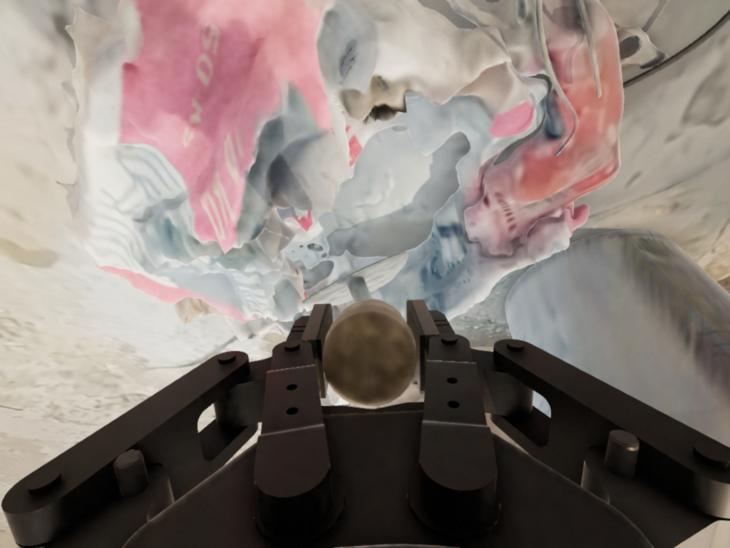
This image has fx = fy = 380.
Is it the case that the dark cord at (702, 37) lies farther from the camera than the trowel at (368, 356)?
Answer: yep
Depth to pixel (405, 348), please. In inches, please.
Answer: ~4.3 in
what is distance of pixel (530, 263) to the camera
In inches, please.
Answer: ~15.7 in
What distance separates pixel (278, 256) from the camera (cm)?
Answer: ~31.9 cm
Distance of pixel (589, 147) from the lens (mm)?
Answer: ~360 mm
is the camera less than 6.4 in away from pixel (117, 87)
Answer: nope
